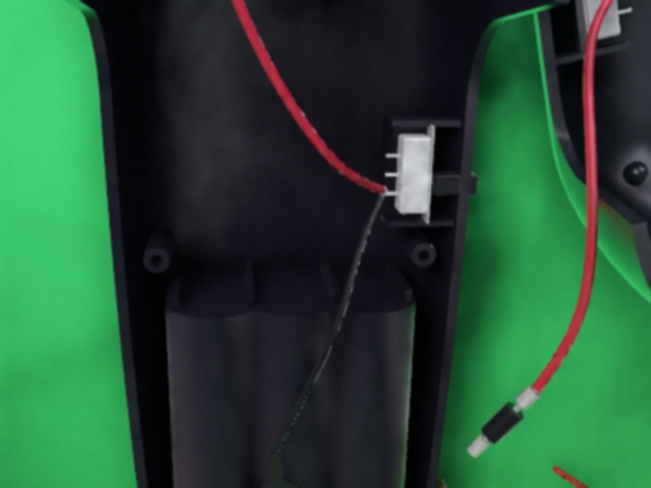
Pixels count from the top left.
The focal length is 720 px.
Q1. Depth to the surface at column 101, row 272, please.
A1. 0.143 m.

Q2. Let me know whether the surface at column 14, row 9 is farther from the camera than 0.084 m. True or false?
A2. True.

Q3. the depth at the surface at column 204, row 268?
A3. 0.136 m.

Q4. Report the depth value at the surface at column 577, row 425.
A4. 0.155 m.

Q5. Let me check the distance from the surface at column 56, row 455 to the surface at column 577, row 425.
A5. 0.112 m.

